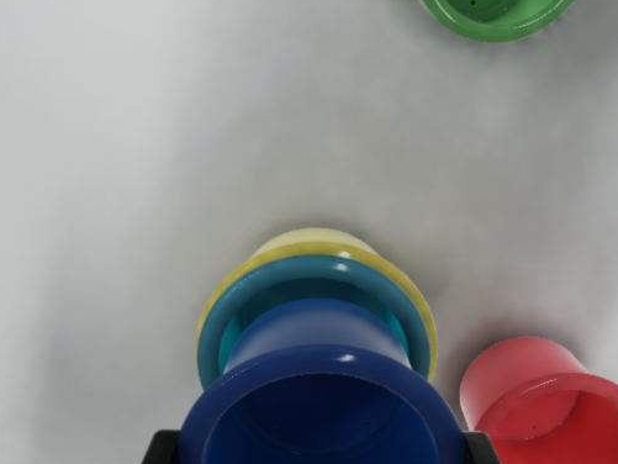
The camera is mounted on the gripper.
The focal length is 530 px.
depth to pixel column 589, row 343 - 9.5 inches
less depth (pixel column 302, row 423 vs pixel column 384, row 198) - pixel column 302, row 423
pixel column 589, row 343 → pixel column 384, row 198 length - 4.6 inches
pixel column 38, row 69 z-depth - 8.0 inches
